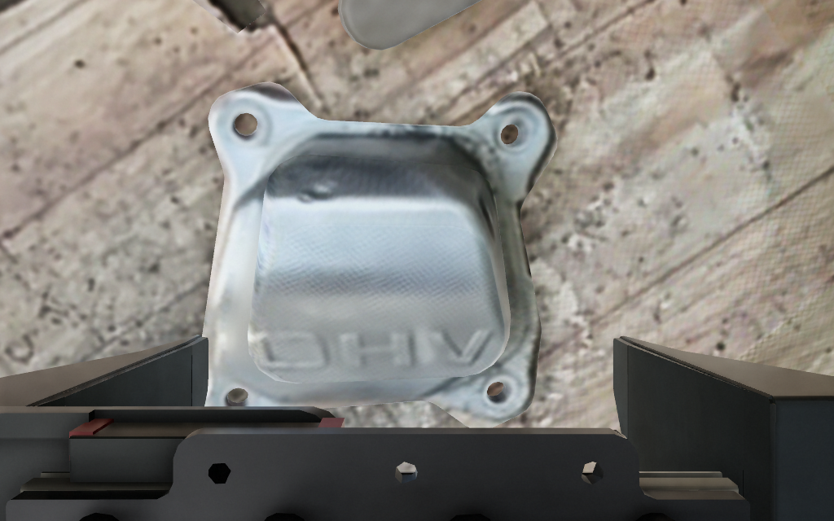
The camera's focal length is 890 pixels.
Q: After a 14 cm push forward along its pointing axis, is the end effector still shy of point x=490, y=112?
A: no
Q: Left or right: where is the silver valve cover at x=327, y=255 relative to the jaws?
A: left
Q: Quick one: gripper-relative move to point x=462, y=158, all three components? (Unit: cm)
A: right 1.4 cm, up 5.7 cm, forward 6.8 cm
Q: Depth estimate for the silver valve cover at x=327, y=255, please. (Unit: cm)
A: 23.4 cm
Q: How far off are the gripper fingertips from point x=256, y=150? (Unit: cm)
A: 9.2 cm
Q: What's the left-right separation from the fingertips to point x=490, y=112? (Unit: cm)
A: right 2.2 cm
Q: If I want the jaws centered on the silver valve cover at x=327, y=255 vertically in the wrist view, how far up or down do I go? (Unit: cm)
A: up 3.0 cm
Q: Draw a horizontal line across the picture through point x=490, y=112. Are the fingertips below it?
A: yes
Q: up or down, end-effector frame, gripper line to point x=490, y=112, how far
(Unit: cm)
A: up 7.0 cm
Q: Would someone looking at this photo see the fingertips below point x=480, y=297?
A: yes
